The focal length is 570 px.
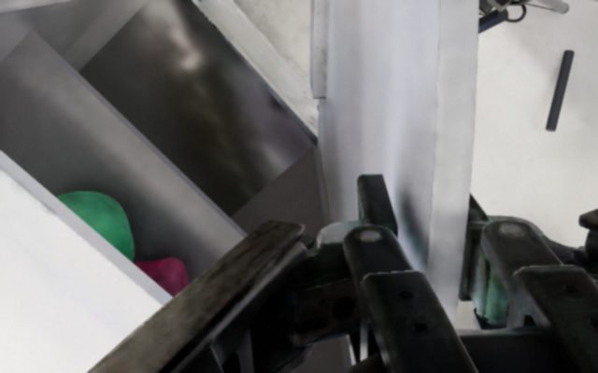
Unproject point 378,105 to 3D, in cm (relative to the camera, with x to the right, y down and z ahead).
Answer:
(3.0, -3.0, 21.1)

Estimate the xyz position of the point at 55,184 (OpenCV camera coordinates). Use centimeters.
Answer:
(-15.4, -0.1, 35.9)

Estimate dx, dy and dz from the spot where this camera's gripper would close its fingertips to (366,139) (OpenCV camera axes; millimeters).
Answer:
(-3, -25, 72)

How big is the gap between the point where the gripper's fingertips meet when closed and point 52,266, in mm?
121

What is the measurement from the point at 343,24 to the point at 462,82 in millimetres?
233

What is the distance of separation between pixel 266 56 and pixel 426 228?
26.43 inches

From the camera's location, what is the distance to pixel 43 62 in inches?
13.03

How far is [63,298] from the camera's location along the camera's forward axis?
0.199 meters

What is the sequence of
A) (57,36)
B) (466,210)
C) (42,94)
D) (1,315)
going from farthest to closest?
(57,36)
(42,94)
(1,315)
(466,210)

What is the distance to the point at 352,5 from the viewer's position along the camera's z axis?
29.6 cm

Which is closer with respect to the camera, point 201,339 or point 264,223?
point 201,339

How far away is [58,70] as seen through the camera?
333 millimetres

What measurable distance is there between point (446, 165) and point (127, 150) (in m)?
0.262

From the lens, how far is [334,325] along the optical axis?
126 mm

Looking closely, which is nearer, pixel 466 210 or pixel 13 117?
pixel 466 210

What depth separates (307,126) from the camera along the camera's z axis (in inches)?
26.11

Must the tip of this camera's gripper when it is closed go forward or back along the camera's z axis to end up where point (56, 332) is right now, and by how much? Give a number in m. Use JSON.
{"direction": "forward", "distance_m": 0.033}

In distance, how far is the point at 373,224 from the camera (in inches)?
5.15

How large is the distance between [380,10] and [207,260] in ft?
0.746

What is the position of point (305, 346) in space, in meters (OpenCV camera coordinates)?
(0.001, 0.036, 0.126)

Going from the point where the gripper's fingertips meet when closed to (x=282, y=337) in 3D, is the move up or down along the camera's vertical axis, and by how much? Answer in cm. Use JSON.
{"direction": "down", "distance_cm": 2.8}

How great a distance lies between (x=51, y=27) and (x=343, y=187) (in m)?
0.210

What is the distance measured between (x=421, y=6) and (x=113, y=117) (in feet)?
0.811

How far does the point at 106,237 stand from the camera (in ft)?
1.040

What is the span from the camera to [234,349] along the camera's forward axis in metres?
0.102

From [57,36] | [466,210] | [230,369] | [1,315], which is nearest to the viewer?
[230,369]

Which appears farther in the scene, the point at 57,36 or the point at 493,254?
the point at 57,36
